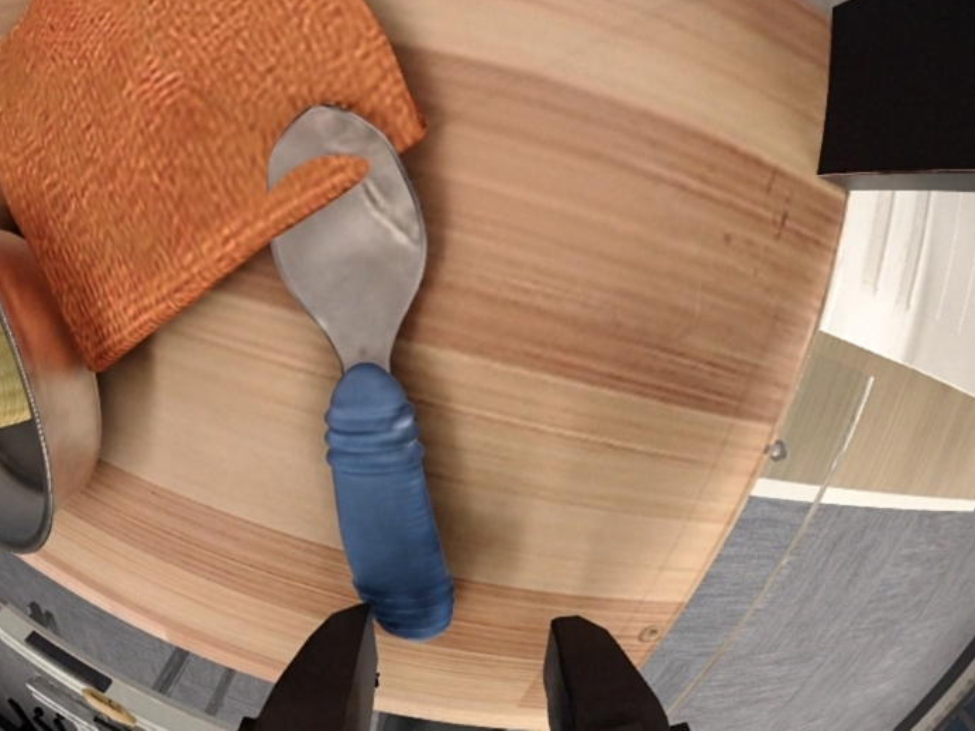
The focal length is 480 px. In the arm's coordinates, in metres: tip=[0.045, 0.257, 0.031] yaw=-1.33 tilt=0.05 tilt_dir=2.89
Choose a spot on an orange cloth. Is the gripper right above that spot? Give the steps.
Orange cloth: at (223, 58)
Where the gripper would land: (460, 593)
Offset right in the picture: about -0.049 m
Offset up in the picture: about 0.129 m
Picture right, in the arm's axes = (cos(yaw), sin(yaw)) = (cos(-1.33), sin(-1.33)) = (0.238, -0.971)
Picture up, in the arm's axes = (-sin(yaw), cos(yaw)) = (0.971, 0.238)
Move = offset right * picture right + offset up * picture up = -0.049 * (0.238, -0.971) + 0.129 * (0.971, 0.238) = (0.114, 0.078) m
Goal = tip + move = (0.045, 0.257) + (0.114, 0.078) = (0.159, 0.335) m
Length of the move = sqrt(0.114^2 + 0.078^2) = 0.138 m
Lined up (within 0.02 m)? 0.138 >= 0.02, so no
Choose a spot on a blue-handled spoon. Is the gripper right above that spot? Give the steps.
Blue-handled spoon: at (343, 278)
Where the gripper would land: (460, 593)
Offset right in the picture: about -0.023 m
Offset up in the picture: about 0.083 m
Picture right, in the arm's axes = (cos(yaw), sin(yaw)) = (cos(-1.33), sin(-1.33)) = (0.238, -0.971)
Picture up, in the arm's axes = (-sin(yaw), cos(yaw)) = (0.971, 0.238)
Move = offset right * picture right + offset up * picture up = -0.023 * (0.238, -0.971) + 0.083 * (0.971, 0.238) = (0.075, 0.042) m
Goal = tip + move = (0.045, 0.257) + (0.075, 0.042) = (0.120, 0.299) m
Length of the move = sqrt(0.075^2 + 0.042^2) = 0.086 m
Lined up (within 0.02 m)? 0.086 >= 0.02, so no
